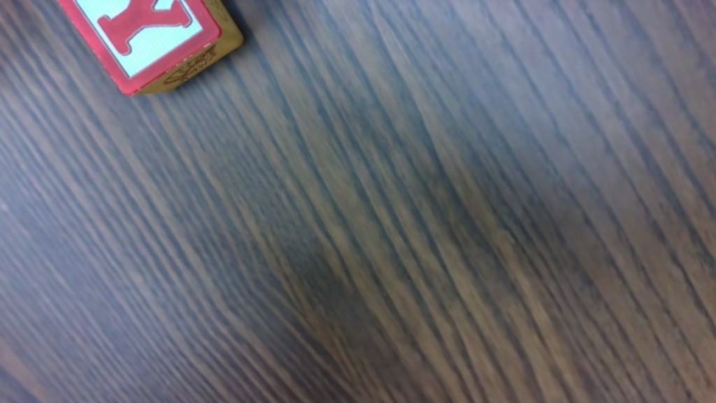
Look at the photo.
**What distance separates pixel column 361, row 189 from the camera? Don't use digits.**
one hundred seventy-two millimetres

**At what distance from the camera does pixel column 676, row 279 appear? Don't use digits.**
one hundred eighty-one millimetres

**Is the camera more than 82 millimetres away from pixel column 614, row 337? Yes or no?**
yes

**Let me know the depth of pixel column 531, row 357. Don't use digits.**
one hundred eighty-seven millimetres

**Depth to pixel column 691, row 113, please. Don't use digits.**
one hundred sixty-eight millimetres

